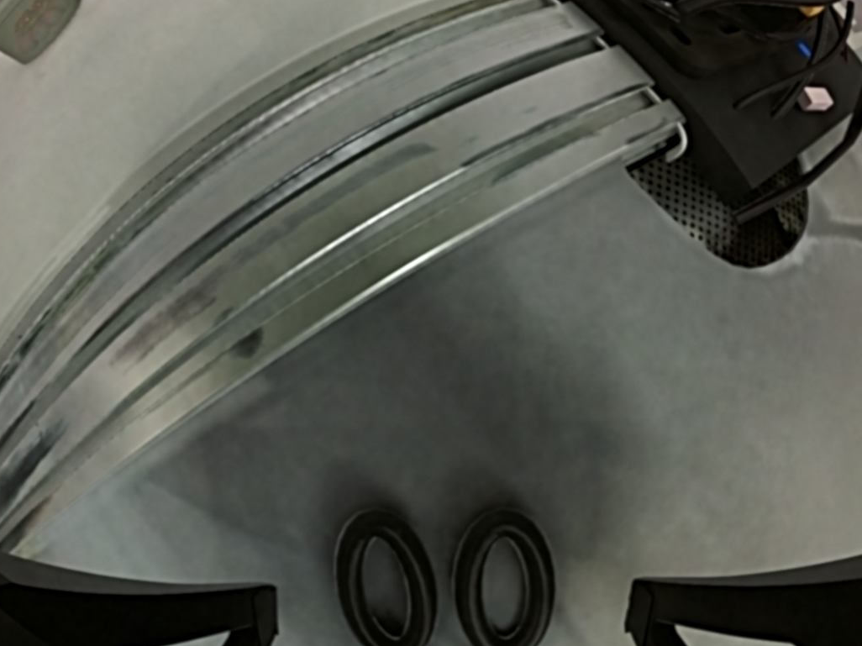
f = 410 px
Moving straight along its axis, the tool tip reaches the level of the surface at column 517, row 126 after 1.6 cm.
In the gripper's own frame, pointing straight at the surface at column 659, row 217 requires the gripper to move up.
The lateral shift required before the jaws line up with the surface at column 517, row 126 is 2.1 cm right.
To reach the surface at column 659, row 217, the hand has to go right.
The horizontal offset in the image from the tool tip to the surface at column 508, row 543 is 1.7 cm right.
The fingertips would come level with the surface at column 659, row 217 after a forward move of 2.0 cm.
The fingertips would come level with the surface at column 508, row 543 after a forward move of 2.5 cm.
